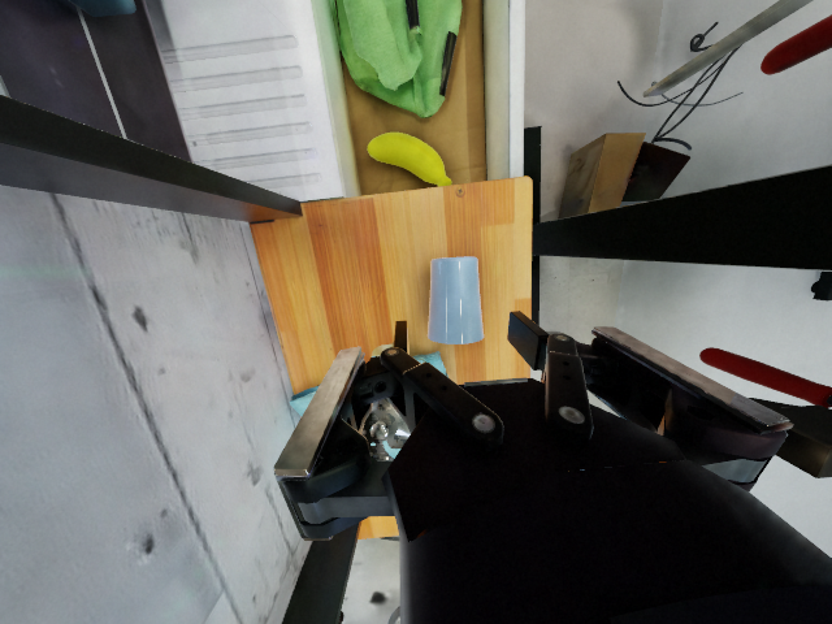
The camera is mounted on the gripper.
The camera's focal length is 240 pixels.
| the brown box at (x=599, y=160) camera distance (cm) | 59.5 |
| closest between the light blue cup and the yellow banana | light blue cup |
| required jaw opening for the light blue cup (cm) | 4.0 |
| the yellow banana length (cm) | 8.0 |
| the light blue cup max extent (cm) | 6.7 |
